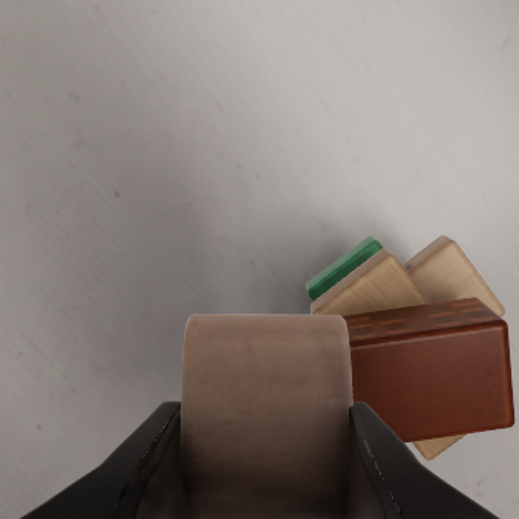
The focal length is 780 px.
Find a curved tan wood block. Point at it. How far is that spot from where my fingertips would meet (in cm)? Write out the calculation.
Where the fingertips would meet: pixel (267, 394), depth ~ 14.0 cm
Curved tan wood block: pixel (271, 441), depth ~ 13.0 cm
Forward = object depth - fingertip depth = 13.0 - 14.0 = -1.0 cm
Right of the fingertips ~ 0.2 cm
Down from the fingertips ~ 0.7 cm
Distance = sqrt(forward**2 + right**2 + down**2) = sqrt((-1.0)**2 + 0.2**2 + 0.7**2) = 1.2 cm
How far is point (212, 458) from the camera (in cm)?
12.9
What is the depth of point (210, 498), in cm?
13.1
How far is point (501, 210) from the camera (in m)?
0.339
